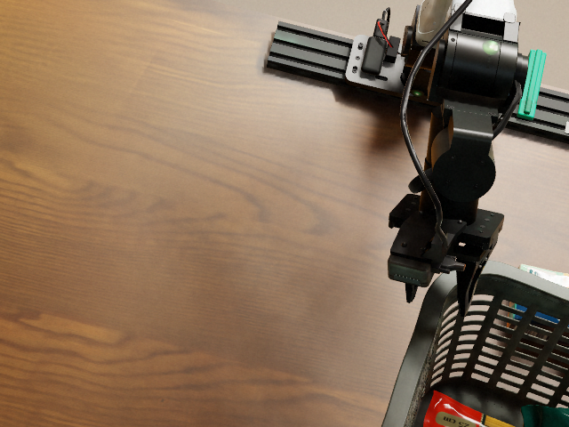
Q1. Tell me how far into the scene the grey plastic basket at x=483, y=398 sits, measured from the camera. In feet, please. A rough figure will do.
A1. 6 ft

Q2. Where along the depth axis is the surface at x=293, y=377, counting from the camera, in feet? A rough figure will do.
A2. 6 ft

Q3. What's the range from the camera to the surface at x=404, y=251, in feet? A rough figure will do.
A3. 5 ft

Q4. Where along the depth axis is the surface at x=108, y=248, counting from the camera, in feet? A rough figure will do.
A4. 6 ft

